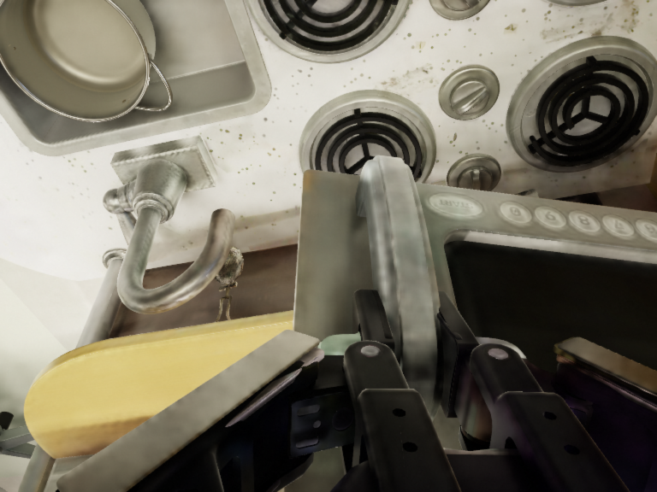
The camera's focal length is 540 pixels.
Question: How much distance separates the camera from the tap spout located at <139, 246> (inches)? Round it.
Answer: 18 inches

Question: Align with the tap lever: left or right?
Answer: left

Question: What's the camera's distance to the hanging utensil located at <224, 277> (inches)? Round it.
Answer: 21 inches

Question: What's the range from the camera to the tap lever (inches)? Round it.
Answer: 20 inches

Question: For a student exercise: find the displacement, in the gripper frame, from the fingertips to the hob knob located at <476, 97>. Measure in inches. Round it.
Answer: right 5 inches / up 2 inches / forward 13 inches

